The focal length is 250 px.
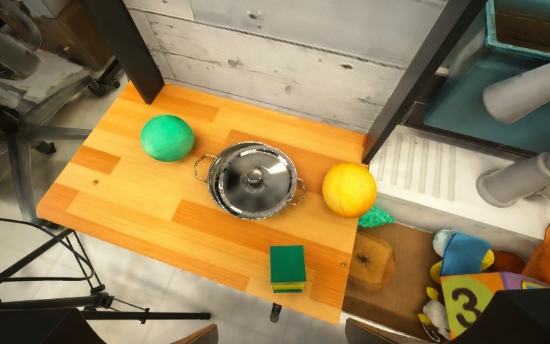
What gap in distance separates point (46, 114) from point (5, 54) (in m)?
0.418

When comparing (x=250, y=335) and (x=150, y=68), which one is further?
(x=250, y=335)

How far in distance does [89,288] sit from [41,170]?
1.745ft

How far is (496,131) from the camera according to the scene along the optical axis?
0.278 m

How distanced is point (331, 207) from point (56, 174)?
1.153 meters

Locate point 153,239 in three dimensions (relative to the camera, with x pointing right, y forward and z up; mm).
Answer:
(-147, 297, -81)

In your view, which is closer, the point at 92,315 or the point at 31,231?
the point at 92,315

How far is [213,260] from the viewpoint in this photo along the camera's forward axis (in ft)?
0.940

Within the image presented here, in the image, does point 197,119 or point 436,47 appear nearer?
point 436,47

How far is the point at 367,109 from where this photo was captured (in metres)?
0.315

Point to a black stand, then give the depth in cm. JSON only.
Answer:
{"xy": [88, 302], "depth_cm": 65.2}

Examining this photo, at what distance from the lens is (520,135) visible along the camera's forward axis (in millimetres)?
272

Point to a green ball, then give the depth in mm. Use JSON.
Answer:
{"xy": [161, 134], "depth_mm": 289}

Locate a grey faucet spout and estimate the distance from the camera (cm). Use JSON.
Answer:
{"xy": [534, 86], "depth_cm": 18.5}

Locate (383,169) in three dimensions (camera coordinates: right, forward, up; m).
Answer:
(0.148, 0.335, 0.003)

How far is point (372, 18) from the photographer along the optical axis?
0.721 ft

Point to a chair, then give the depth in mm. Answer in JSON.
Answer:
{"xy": [23, 130], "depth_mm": 837}

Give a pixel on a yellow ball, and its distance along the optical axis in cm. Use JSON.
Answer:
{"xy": [348, 185], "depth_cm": 26.6}

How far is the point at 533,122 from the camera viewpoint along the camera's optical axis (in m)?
0.250

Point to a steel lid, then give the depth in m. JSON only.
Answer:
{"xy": [250, 181], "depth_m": 0.281}

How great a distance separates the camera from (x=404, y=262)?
0.377m

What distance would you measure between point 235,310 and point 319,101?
0.710 m

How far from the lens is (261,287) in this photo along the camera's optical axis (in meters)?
0.275
